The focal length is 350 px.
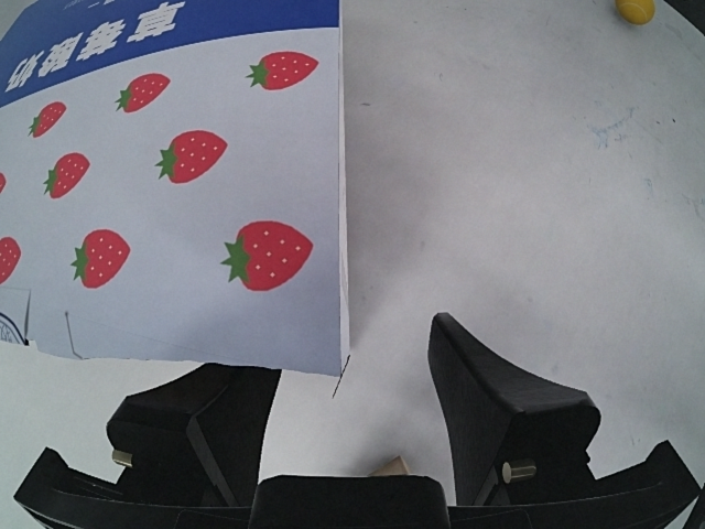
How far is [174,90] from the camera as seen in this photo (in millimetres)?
89

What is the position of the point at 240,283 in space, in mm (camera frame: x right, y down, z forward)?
(-25, 4, 76)

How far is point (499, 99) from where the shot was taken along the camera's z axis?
0.778 ft

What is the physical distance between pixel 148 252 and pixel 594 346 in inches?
10.10

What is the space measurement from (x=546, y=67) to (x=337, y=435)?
342 mm

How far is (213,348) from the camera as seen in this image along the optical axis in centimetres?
7.2

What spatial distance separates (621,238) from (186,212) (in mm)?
284

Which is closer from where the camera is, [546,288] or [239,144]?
[239,144]

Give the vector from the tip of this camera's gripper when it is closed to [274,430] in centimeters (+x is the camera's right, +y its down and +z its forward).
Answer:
(-4.7, 7.2, 6.0)

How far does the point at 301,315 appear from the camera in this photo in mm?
74

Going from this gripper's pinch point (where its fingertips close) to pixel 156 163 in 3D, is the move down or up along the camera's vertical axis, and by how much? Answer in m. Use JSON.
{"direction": "up", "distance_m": 0.054}

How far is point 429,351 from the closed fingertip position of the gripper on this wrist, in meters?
0.029

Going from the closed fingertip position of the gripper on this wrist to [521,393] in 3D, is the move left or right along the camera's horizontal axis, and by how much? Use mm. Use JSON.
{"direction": "right", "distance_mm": 35}

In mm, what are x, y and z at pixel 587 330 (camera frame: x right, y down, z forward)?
(162, 45, 199)

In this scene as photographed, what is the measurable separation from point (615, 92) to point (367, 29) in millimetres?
251

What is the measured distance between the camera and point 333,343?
73 mm

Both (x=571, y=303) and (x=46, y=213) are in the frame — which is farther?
(x=571, y=303)

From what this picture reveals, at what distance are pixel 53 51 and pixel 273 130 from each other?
0.139 meters

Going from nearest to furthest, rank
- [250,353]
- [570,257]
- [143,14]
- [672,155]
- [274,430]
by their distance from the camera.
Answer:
[250,353]
[143,14]
[274,430]
[570,257]
[672,155]

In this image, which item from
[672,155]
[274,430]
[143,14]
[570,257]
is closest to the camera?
[143,14]

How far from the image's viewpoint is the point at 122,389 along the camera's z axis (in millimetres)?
189

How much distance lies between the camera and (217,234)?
78 mm

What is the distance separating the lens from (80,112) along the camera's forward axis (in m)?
0.088

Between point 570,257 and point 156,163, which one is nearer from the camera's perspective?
point 156,163

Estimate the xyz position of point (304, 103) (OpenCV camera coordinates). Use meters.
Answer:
(-0.013, -0.043, 0.086)

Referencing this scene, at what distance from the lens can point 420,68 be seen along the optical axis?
0.242 m
